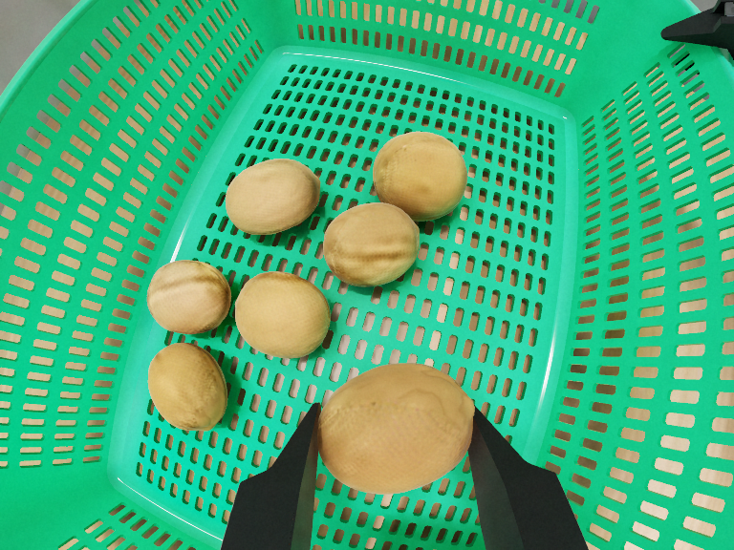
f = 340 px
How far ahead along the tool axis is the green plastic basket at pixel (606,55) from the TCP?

8.6 centimetres.

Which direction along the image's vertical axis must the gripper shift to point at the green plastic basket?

Up.

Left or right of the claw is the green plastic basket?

Right.

